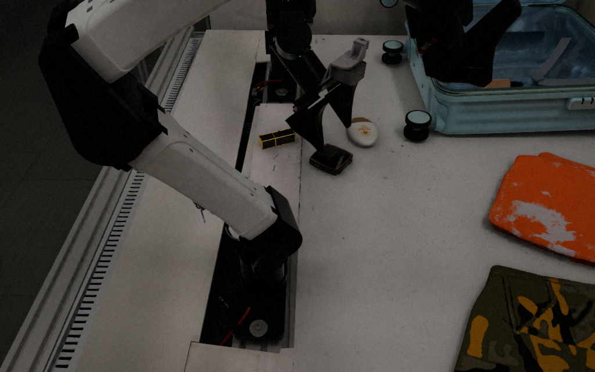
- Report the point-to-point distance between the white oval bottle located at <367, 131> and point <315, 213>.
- about 0.246 meters
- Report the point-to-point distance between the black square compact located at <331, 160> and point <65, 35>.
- about 0.593 meters
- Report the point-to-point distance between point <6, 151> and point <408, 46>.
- about 1.957 meters
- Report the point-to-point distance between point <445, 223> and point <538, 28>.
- about 0.694 meters
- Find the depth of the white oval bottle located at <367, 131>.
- about 0.956 meters
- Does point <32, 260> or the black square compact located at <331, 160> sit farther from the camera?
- point <32, 260>
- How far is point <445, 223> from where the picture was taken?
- about 0.794 meters
